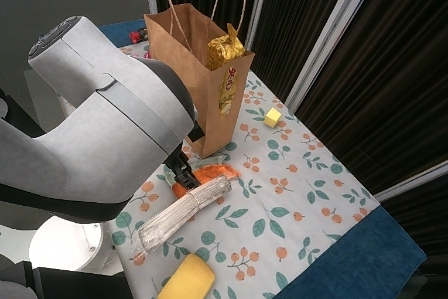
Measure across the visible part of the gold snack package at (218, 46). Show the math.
True size ~ 5.9 cm
Endpoints: (206, 52), (237, 38)
Size in pixels = sqrt((237 - 206)**2 + (52 - 38)**2) = 34 px
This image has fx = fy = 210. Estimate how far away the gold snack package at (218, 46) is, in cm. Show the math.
Distance from the camera = focal length * true size / size in pixels = 210 * 5.9 / 34 = 36.4 cm
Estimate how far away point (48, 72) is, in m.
0.203
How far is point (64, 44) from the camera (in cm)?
19.0
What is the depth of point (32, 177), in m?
0.126
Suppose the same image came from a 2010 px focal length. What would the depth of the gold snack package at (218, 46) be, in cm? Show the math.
Distance from the camera = focal length * true size / size in pixels = 2010 * 5.9 / 34 = 348.8 cm
